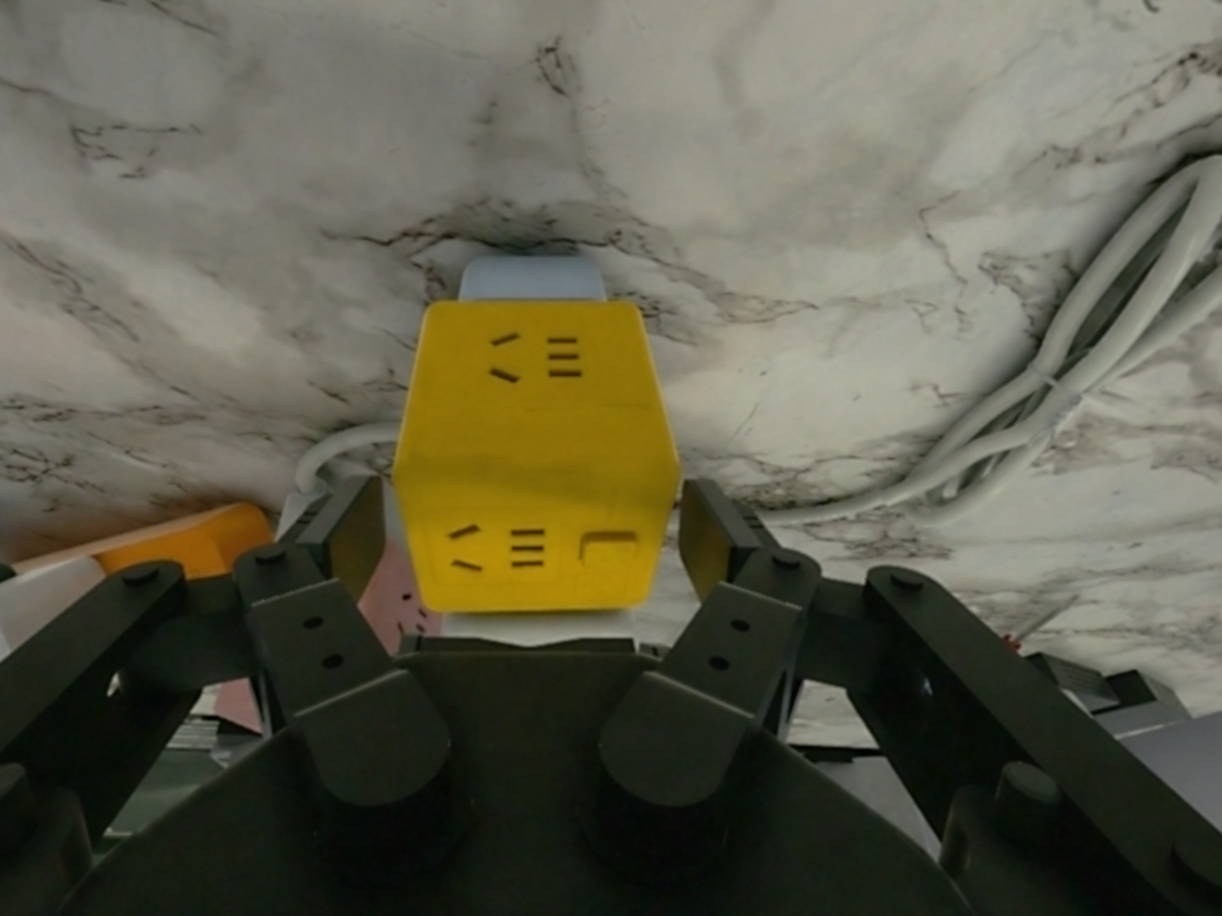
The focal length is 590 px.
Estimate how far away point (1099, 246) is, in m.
0.19
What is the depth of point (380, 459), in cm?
25.0
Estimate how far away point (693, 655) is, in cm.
7.3
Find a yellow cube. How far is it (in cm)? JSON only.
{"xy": [570, 389], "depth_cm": 13.2}
